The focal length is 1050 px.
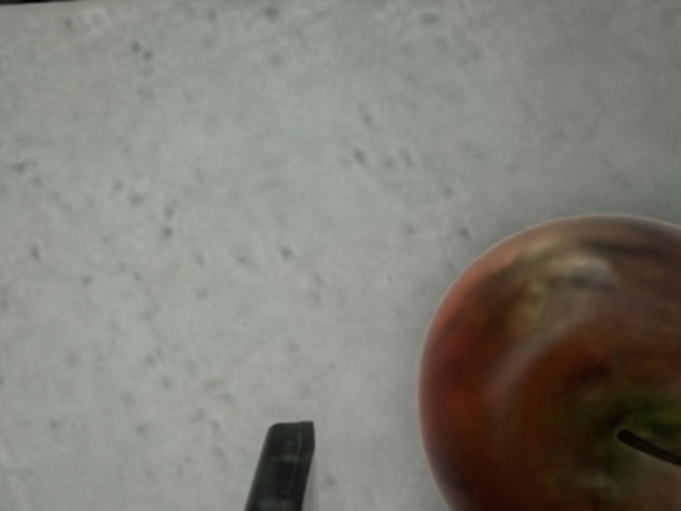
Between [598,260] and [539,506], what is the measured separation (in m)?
0.04

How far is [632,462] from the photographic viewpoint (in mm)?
164

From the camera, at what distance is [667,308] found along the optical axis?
0.15 m

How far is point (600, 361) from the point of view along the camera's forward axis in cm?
15.7

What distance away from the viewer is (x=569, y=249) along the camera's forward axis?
0.16 meters

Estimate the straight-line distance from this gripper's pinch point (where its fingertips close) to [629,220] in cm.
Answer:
3.5

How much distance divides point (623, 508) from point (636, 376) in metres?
0.02

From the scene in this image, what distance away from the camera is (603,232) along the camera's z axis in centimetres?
16.7

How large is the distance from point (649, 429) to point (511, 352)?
2.6cm

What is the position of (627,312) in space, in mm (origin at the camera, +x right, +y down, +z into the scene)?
(43, 9, 155)

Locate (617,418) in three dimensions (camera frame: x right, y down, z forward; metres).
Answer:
(0.044, 0.025, 0.164)

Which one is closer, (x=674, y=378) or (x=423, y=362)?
(x=674, y=378)

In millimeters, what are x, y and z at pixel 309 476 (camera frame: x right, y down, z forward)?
(-4, 29, 137)

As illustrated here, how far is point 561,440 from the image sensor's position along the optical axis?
16.0 centimetres

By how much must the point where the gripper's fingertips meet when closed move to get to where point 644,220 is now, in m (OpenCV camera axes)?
(0.011, -0.034, 0.006)

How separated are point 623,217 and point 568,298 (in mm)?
25

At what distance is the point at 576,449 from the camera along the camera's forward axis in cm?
16.1

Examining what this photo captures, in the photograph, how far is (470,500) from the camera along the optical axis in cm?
16.6

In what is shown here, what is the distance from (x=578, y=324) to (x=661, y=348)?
0.01 metres

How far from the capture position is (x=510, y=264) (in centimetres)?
16.8
